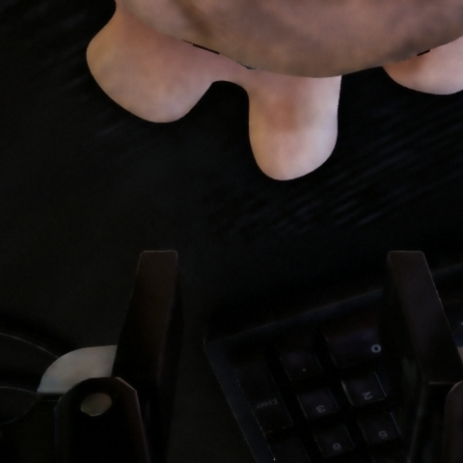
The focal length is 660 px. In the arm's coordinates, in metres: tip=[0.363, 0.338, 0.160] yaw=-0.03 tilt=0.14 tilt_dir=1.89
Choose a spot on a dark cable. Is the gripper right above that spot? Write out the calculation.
Dark cable: pixel (55, 350)
Spot straight below the gripper: (284, 145)
Gap right in the image ≈ -0.099 m
Gap up in the image ≈ -0.100 m
Image right, in the arm's axes = (cos(yaw), sin(yaw)) = (cos(-0.03), sin(-0.03)) = (1.000, -0.030)
Image up, in the arm's axes = (-sin(yaw), cos(yaw)) = (0.030, 1.000)
Move = gap right · image right + gap up · image up = -0.099 · (1.000, -0.030) + (-0.100) · (0.030, 1.000) = (-0.102, -0.097) m
Target = tip + move = (0.363, 0.338) + (-0.102, -0.097) = (0.261, 0.241) m
Length of the move = √((-0.102)² + (-0.097)²) = 0.141 m
Lined up (within 0.02 m)? 0.141 ≥ 0.02, so no
